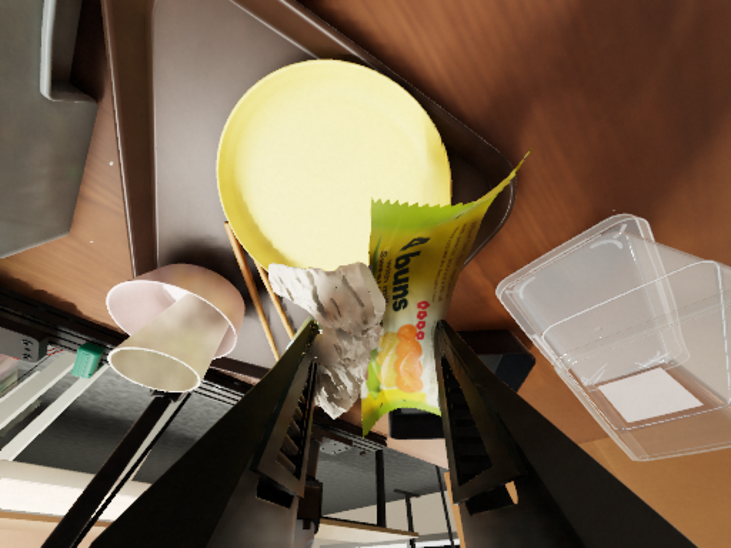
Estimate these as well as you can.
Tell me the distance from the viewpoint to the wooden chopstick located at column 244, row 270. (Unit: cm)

23.4 centimetres

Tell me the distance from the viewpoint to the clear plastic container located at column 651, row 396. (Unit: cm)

31.7 centimetres

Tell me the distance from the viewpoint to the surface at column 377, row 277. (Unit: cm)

8.2 centimetres

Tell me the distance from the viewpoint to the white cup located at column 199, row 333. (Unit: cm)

21.6 centimetres

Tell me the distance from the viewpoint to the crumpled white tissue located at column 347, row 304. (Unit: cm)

7.3 centimetres

